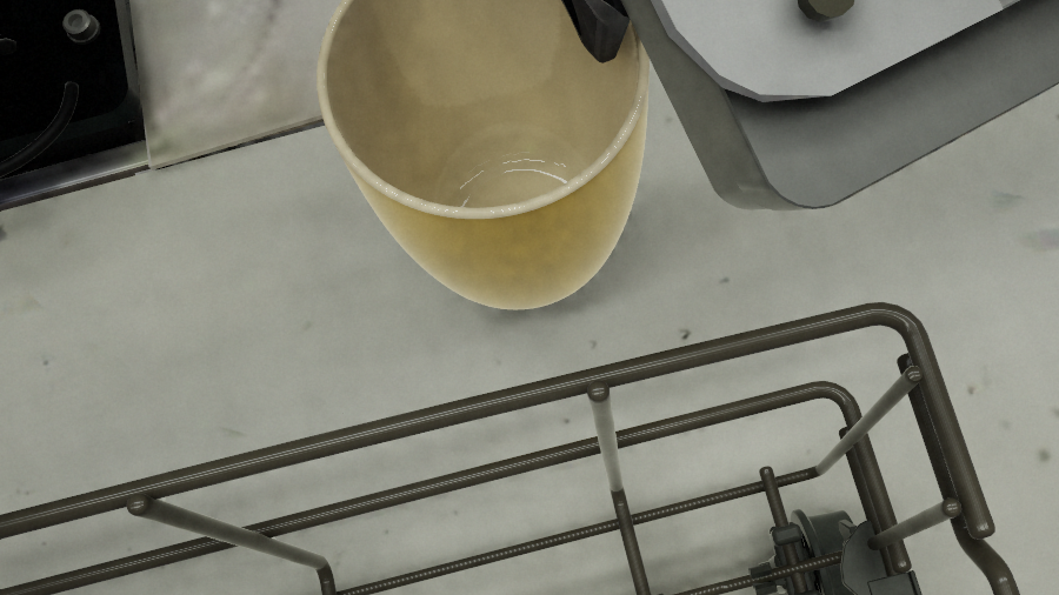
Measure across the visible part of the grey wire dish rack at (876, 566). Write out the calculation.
Physical size: about 16.3 cm
Opposite edges: (97, 489), (981, 489)
Size in the image = 981 - 97 = 884 px
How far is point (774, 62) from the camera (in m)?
0.114
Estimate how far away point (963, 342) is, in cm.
37.6
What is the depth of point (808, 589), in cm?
31.3
